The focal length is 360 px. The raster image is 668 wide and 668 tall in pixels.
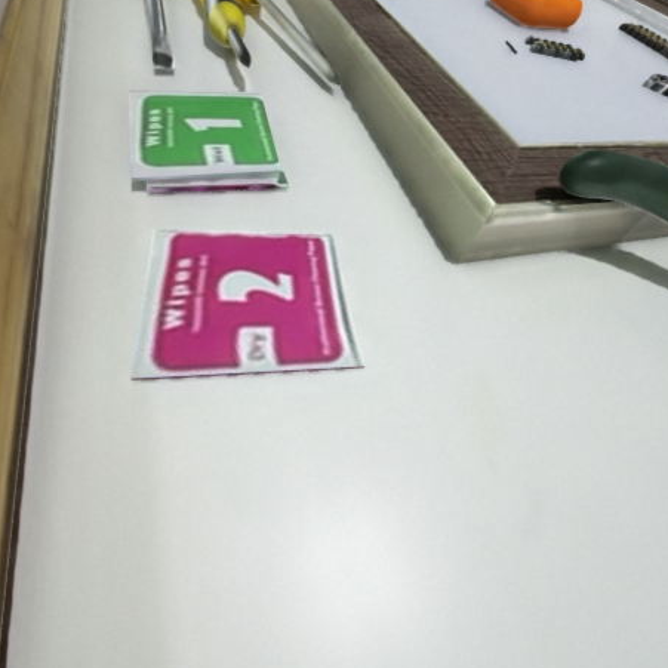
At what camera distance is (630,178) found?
86mm

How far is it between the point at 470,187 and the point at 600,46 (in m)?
0.18

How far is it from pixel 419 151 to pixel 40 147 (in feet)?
0.31

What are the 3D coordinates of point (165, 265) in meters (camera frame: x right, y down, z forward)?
(-0.037, -0.015, 0.076)

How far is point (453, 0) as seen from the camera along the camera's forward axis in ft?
0.65

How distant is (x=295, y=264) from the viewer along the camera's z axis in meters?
0.08

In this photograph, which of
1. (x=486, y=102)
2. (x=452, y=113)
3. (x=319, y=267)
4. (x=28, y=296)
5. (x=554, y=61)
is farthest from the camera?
(x=554, y=61)

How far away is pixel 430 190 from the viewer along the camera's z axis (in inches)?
3.97

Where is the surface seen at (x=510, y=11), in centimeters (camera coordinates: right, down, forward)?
(8.8, -16.5, 19.3)

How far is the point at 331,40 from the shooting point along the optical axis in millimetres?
144

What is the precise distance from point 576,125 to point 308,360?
13.4cm

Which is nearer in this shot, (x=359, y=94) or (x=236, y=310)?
(x=236, y=310)

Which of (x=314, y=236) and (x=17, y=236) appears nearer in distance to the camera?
(x=17, y=236)

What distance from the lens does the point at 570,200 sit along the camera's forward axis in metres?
0.09

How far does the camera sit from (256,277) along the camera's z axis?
3.09 inches

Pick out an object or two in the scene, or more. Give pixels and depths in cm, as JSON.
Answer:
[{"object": "pink wipe packet", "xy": [209, 331], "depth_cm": 7.0}, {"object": "orange watch", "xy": [541, 11], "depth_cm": 18.5}, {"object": "green wipe packet", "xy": [212, 125], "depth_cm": 10.2}]

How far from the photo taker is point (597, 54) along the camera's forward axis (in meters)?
0.19

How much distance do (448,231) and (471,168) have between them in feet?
0.05
